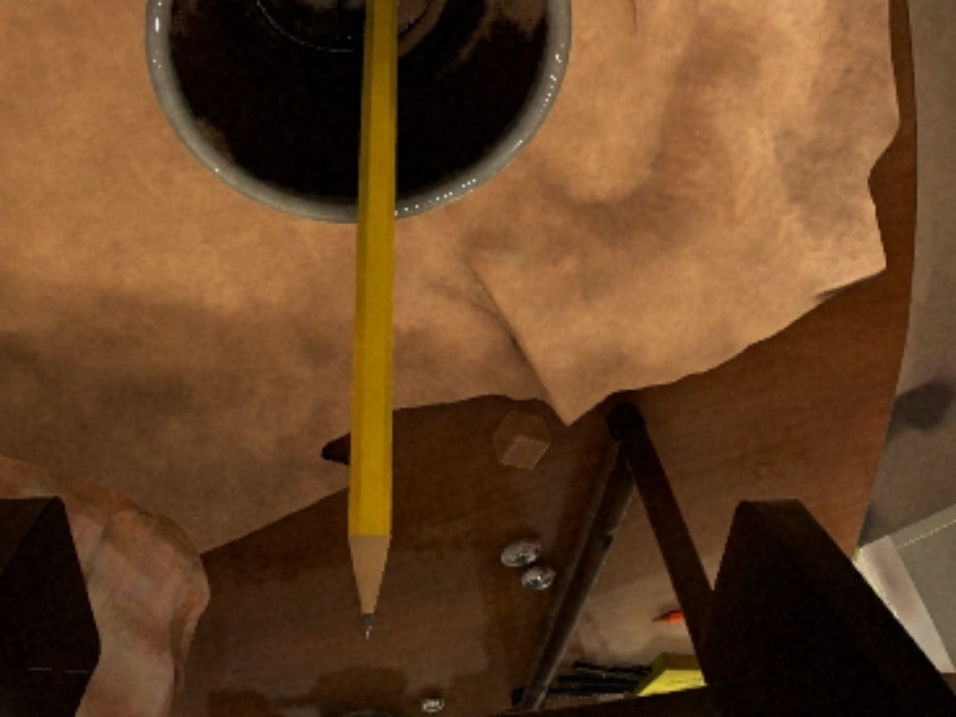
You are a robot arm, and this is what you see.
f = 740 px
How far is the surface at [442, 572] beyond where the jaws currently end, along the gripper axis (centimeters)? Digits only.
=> 26.1
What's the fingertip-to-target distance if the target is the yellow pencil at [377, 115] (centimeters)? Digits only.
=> 9.5
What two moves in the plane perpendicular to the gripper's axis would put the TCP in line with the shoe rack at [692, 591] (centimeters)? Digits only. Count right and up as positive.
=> (11.0, -11.1)
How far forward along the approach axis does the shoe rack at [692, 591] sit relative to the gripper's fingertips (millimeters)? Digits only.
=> 135
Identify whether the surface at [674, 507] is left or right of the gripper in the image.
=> right
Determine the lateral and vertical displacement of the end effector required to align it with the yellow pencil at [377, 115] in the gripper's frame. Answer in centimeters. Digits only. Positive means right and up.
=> (-0.3, 4.4)
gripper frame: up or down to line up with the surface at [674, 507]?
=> down
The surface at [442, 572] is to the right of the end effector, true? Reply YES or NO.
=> YES.
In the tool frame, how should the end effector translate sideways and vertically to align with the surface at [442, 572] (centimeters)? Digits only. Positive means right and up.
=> (3.0, -19.1)
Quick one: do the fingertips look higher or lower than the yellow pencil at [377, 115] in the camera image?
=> Lower.
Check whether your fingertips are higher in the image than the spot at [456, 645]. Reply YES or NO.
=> YES.
